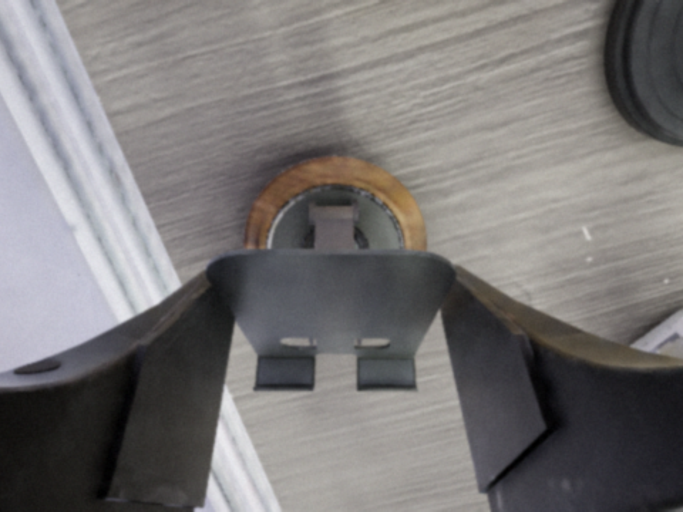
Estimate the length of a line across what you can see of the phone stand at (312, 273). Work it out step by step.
Actual span ≈ 6.7 cm
Edge pixels: (204, 273), (456, 273)
Span in pixels = 456 - 204 = 252 px
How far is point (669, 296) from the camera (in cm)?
29.1
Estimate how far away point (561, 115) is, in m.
0.246
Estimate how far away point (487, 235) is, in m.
0.269
